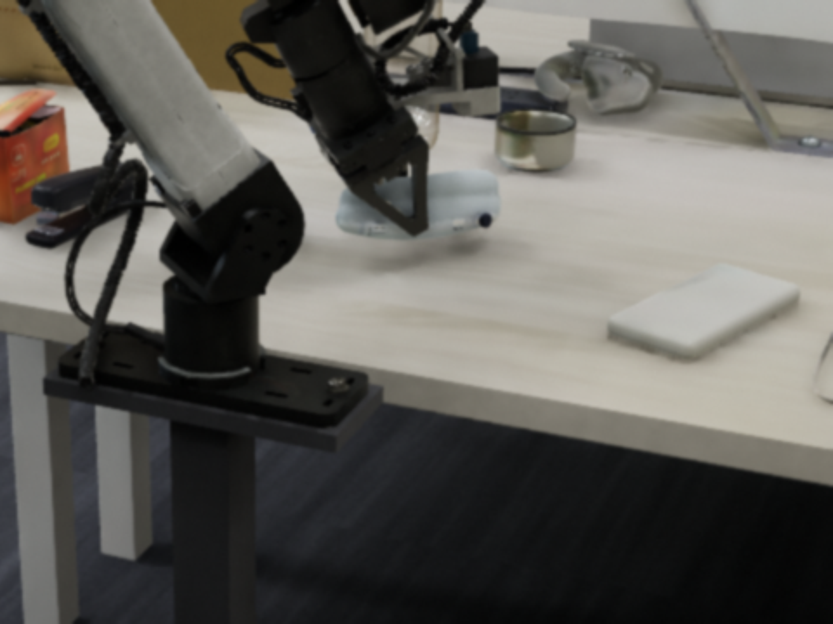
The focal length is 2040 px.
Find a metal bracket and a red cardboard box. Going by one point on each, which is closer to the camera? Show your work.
Metal bracket: pixel (738, 82), depth ≈ 182.3 cm
Red cardboard box: pixel (16, 165), depth ≈ 164.4 cm
Compare the depths: 164.4 < 182.3
Closer to the camera: red cardboard box
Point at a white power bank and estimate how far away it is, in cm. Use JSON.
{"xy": [689, 316], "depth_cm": 144.1}
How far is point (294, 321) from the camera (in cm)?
147.3
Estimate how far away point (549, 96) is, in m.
1.899
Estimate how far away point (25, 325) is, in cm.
150.9
